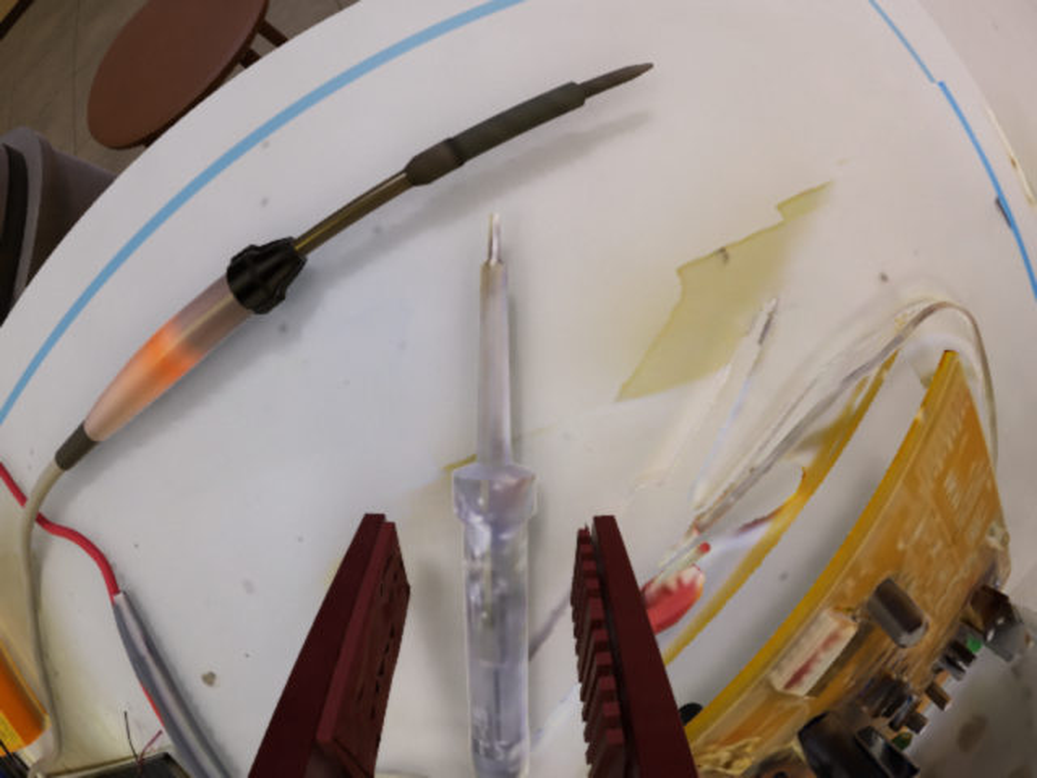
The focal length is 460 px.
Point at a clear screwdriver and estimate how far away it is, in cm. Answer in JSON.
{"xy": [491, 598], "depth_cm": 8.6}
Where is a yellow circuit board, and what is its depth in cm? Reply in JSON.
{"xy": [906, 644], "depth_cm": 5.4}
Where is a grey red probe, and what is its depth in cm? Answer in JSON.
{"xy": [180, 733], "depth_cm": 9.3}
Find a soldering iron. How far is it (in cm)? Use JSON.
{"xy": [141, 381], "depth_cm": 8.9}
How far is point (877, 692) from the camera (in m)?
0.060
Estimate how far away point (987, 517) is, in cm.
7.6
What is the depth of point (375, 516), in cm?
7.9
